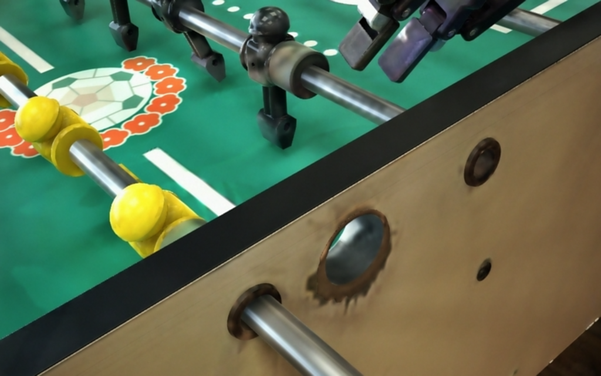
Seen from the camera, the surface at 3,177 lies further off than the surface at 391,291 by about 17.2 centimetres.
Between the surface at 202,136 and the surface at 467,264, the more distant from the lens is the surface at 202,136.
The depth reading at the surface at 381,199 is 33.0 centimetres.
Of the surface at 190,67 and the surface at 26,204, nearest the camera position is the surface at 26,204.
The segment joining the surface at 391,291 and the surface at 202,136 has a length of 24.7 centimetres.
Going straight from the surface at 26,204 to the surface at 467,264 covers 31.2 centimetres.
